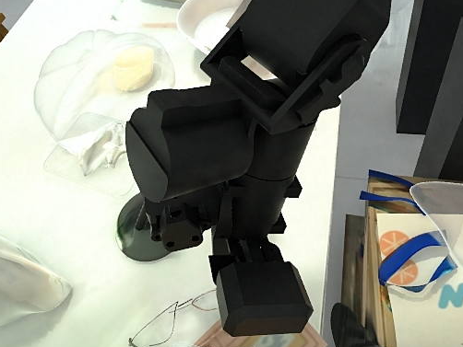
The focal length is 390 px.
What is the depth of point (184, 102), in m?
0.216
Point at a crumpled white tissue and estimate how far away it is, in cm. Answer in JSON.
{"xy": [92, 149], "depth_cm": 55.2}
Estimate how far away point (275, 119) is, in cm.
21.8
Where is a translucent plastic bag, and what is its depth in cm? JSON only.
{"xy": [2, 270], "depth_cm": 39.7}
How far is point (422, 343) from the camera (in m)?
0.457
